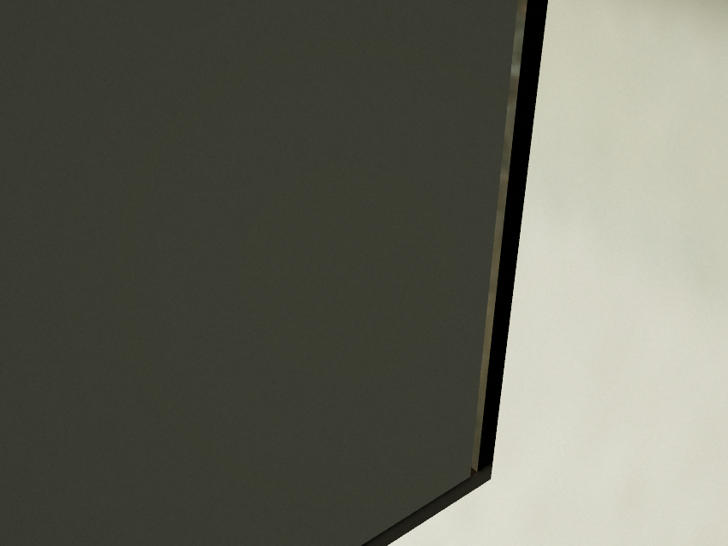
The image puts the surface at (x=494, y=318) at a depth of 2.60 metres.
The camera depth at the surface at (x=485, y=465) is 2.97 metres.
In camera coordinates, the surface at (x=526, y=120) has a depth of 2.27 metres.
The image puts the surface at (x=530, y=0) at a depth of 2.07 metres.
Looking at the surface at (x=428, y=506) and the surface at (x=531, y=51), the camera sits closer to the surface at (x=531, y=51).
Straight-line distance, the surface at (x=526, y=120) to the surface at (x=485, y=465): 1.22 metres.
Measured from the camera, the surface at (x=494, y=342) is 2.66 metres away.
